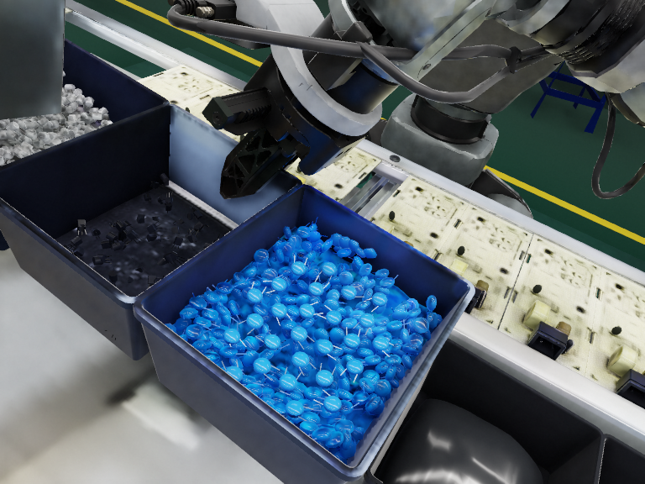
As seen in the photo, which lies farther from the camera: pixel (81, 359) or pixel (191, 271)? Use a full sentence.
Depth comparison of pixel (81, 359) and pixel (191, 271): the farther is pixel (81, 359).
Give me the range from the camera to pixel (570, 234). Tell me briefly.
The distance between the lens and pixel (570, 234) is 193.8 cm.
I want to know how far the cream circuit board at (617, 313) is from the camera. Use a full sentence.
Relative to the camera, the cream circuit board at (617, 313) sits at a depth of 42.2 cm.
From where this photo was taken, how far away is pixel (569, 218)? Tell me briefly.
Along the camera's viewing axis, pixel (569, 218) is 202.1 cm out.
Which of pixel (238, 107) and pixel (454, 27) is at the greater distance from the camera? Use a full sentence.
Ranking pixel (238, 107) and pixel (454, 27) by depth, the farther comes out as pixel (238, 107).
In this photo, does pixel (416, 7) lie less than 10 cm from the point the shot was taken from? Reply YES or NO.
NO
